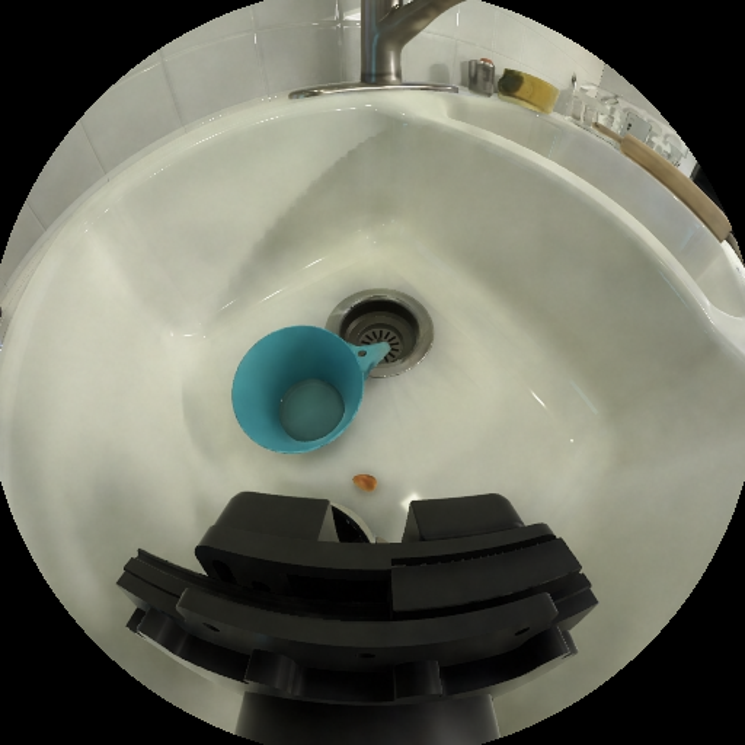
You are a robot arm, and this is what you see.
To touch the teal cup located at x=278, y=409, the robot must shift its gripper 8.2 centimetres left, 4.1 centimetres up and 10.7 centimetres forward.
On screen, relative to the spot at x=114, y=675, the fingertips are higher.
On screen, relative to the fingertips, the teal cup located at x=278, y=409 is higher.
